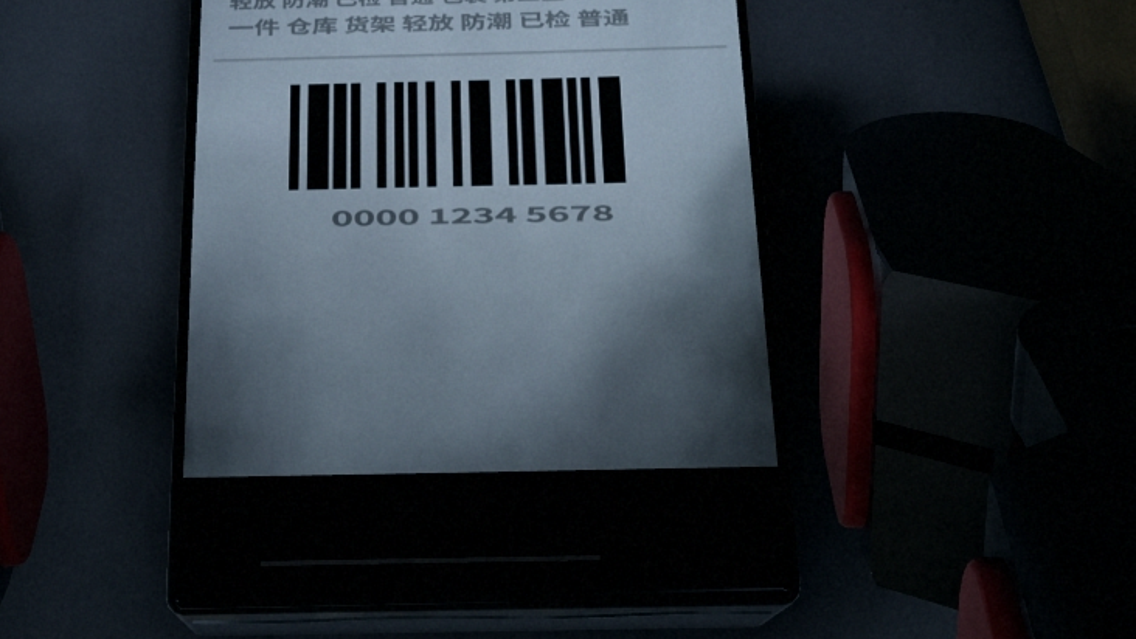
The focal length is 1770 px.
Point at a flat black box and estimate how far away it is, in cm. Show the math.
Position in the image: (368, 171)
Endpoints: (183, 170), (761, 170)
Size in pixels = 761 - 183 = 578 px
True size ≈ 7.7 cm
Depth = focal length * true size / size in pixels = 1770 * 7.7 / 578 = 23.6 cm
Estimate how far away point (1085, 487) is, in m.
0.136
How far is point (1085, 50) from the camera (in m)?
0.247
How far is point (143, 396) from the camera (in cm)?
25.2
